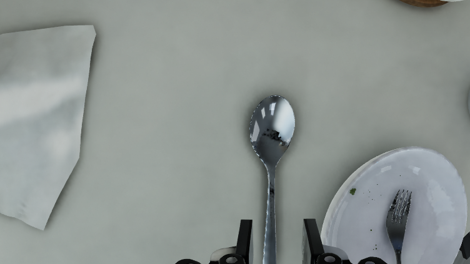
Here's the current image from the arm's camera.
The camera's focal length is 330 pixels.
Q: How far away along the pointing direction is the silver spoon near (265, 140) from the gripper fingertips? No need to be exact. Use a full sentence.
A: Measured along the approach axis, the fingertips are short of the silver spoon near (265, 140) by 12 centimeters.
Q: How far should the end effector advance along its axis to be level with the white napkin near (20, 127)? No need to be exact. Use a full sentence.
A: The gripper's remaining advance to be level with the white napkin near (20, 127) is 5 centimeters.
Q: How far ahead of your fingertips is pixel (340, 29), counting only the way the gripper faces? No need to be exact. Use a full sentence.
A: The approach depth from the fingertips to pixel (340, 29) is about 16 centimeters.
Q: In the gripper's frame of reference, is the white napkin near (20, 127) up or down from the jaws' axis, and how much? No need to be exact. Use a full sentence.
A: The up/down move of the end effector in its own frame that lines it up with the white napkin near (20, 127) is 6 centimeters up.
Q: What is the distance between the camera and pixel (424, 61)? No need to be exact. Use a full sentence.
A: The depth of pixel (424, 61) is 33 centimeters.
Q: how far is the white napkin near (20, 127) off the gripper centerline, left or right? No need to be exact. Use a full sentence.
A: Compared with the fingertips, the white napkin near (20, 127) sits off to the side by 22 centimeters left.
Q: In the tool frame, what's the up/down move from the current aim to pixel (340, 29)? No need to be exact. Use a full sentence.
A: In the end effector frame, the vertical misalignment between the approach axis and pixel (340, 29) is 13 centimeters up.
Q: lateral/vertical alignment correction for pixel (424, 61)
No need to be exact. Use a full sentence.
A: Relative to where the gripper currently aims, pixel (424, 61) lies 17 centimeters right and 10 centimeters up.
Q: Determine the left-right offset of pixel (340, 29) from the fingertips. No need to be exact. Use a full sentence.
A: With respect to the gripper tips, the lateral displacement of pixel (340, 29) is 7 centimeters right.
